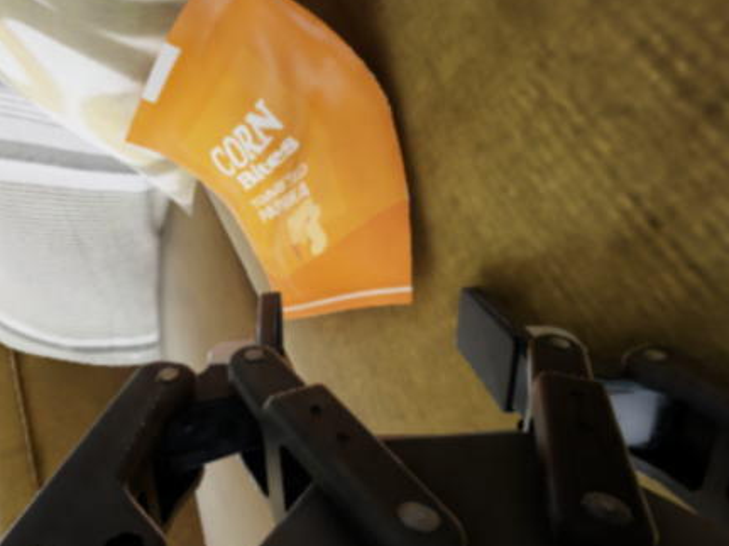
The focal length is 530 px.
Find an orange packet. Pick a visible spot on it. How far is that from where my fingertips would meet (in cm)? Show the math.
Where the fingertips would meet: pixel (367, 315), depth ≈ 17.0 cm
Orange packet: pixel (266, 159), depth ≈ 22.3 cm
Forward = object depth - fingertip depth = 22.3 - 17.0 = 5.3 cm
Right of the fingertips ≈ -3.5 cm
Down from the fingertips ≈ -6.1 cm
Straight-line distance = √(forward² + right² + down²) = √(5.3² + (-3.5)² + (-6.1)²) = 8.8 cm
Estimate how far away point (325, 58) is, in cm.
18.2
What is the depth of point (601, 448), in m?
0.081
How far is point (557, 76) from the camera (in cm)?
12.9
